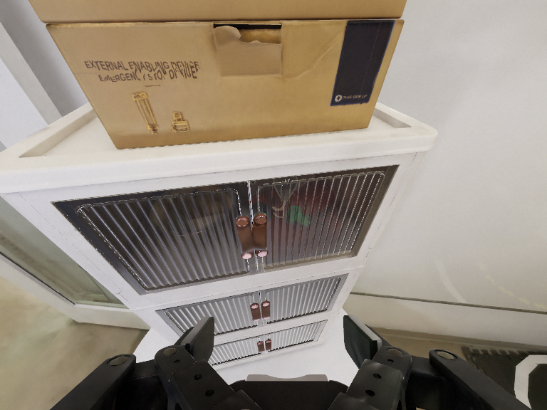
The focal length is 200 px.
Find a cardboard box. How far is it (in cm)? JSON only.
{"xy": [127, 80], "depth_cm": 18.3}
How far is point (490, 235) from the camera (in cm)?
72.9
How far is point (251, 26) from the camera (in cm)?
17.7
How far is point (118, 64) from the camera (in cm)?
17.5
